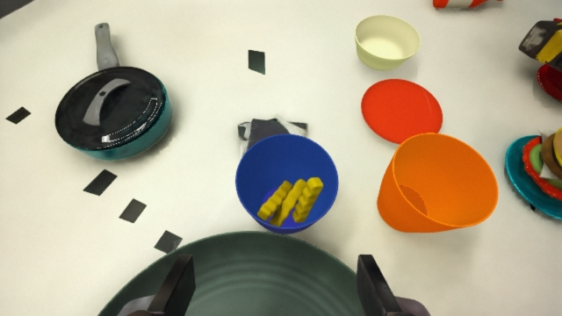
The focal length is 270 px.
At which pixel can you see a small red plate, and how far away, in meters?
(390,114), 0.326 meters

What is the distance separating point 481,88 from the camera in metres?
0.356

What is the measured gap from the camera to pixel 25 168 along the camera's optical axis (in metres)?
0.290

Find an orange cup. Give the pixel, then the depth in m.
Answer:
[455, 196], 0.244 m

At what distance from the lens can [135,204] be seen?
27.4 cm

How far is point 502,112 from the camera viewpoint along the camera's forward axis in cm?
33.8

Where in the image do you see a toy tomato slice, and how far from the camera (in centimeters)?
[543,184], 27.0 centimeters

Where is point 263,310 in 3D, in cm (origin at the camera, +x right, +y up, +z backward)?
(-1.4, -12.6, -22.6)

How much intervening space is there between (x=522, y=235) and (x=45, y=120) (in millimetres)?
528

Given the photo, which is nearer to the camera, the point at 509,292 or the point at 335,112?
the point at 509,292

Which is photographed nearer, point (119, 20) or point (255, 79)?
point (255, 79)

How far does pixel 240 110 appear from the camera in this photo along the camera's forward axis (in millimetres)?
331

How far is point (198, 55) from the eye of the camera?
37.3 cm

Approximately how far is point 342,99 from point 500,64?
23.4cm

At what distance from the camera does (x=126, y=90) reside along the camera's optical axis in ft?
0.972

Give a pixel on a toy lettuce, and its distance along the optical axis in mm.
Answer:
(535,162), 278 mm

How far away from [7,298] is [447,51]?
56.3 cm

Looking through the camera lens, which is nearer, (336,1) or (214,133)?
(214,133)

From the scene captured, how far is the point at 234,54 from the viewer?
0.375 metres

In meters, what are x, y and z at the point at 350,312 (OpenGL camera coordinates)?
(0.057, -0.126, -0.222)

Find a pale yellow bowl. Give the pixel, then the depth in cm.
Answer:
[388, 38], 37.8 cm

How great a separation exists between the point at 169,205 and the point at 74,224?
0.294ft

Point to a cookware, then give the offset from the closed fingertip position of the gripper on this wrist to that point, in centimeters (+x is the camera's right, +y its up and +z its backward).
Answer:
[118,109], offset (-16.6, 10.7, -12.8)
